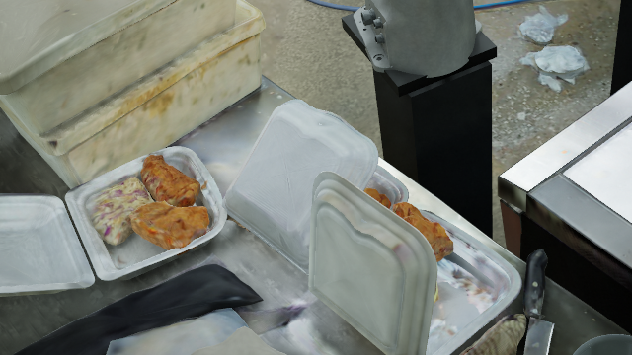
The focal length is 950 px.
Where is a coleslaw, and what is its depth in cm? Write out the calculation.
Pixel: (115, 227)
Endpoints: (93, 225), (151, 195)
Size in pixels = √((151 − 93)² + (225 − 195)²) = 65 px
Real size ≈ 9.0 cm
Distance from the camera = focal length × real size / size in pixels = 950 × 9.0 / 65 = 131.5 cm
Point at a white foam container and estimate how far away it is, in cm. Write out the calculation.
Pixel: (394, 312)
Endpoints: (311, 216), (480, 329)
Size in pixels = √((480 − 311)² + (329 − 216)²) = 203 px
Real size ≈ 23.3 cm
Distance from the camera = focal length × real size / size in pixels = 950 × 23.3 / 203 = 109.0 cm
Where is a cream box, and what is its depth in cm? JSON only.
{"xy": [190, 22], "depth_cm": 131.5}
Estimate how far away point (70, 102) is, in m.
1.270
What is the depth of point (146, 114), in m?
1.360
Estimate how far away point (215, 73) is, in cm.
141.0
